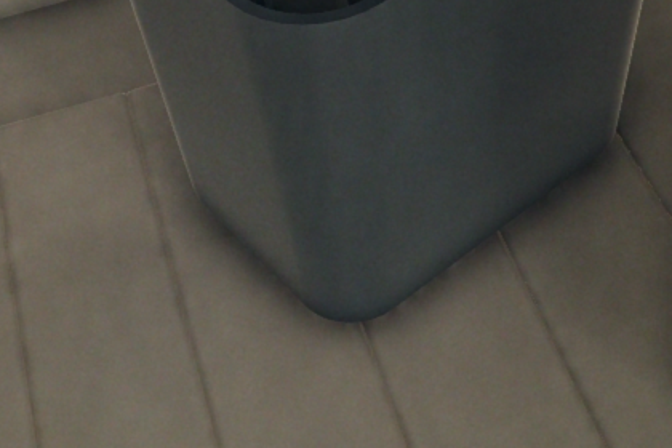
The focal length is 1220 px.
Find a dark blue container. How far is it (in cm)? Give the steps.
Location: (484, 111)
Edges: (153, 70), (633, 42)
Span in pixels = √((633 - 153)² + (70 - 42)²) = 481 px
Real span ≈ 8.0 cm
Depth = focal length · real span / span in pixels = 1220 · 8.0 / 481 = 20.3 cm
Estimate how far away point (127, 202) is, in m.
0.24
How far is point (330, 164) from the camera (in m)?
0.18
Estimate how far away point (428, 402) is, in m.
0.20
